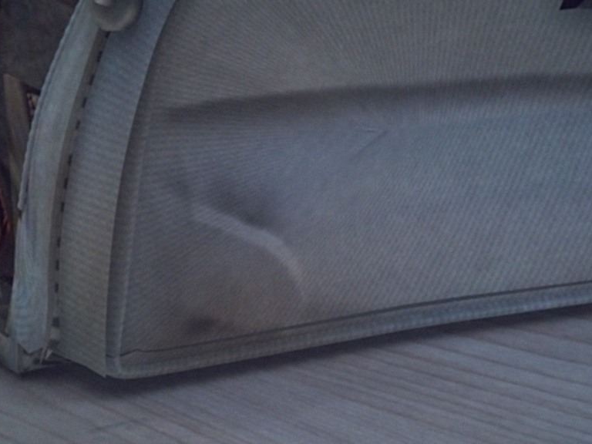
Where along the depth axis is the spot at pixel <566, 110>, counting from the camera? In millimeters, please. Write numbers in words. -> four hundred thirty-four millimetres
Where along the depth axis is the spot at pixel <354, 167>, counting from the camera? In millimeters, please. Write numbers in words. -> four hundred nineteen millimetres
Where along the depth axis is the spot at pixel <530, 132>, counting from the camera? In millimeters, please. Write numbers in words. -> four hundred thirty-four millimetres
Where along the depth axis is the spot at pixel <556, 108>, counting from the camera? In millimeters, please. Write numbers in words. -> four hundred thirty-two millimetres
